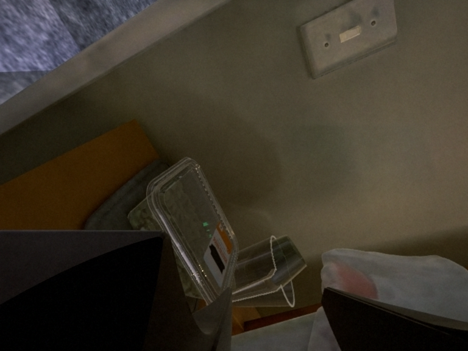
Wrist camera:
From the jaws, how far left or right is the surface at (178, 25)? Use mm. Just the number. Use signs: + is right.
-101

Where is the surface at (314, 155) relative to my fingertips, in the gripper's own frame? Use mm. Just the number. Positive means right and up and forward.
122, -17, 293

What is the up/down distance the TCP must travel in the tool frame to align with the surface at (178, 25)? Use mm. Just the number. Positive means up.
176

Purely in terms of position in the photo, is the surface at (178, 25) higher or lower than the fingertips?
higher

